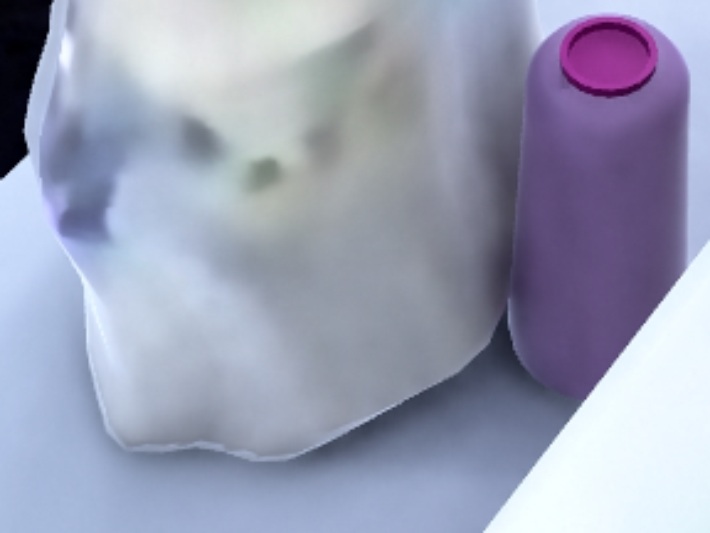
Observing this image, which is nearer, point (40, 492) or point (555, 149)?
point (555, 149)

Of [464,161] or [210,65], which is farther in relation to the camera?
[464,161]

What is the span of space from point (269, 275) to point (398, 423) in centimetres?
10.4

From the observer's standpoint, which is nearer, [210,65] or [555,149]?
[210,65]

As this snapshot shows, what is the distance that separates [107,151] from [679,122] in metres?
0.151

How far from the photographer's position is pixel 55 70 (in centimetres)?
44.6

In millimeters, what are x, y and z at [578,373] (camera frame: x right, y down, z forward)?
(70, 33, 540)

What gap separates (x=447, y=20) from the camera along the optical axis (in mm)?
463

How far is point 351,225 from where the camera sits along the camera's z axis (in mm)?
474

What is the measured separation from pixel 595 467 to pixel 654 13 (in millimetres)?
381

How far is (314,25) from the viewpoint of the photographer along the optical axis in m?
0.435

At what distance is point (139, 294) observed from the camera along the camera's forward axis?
0.495m

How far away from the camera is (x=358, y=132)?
45.4 cm

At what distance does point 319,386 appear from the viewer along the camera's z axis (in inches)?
20.18

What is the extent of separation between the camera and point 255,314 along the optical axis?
1.603ft

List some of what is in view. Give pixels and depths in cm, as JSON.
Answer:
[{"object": "purple cylinder", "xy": [590, 129], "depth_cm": 45.4}]

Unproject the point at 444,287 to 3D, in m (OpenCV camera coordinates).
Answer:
(0.026, 0.006, 0.509)

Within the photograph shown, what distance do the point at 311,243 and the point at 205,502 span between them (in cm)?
11.7
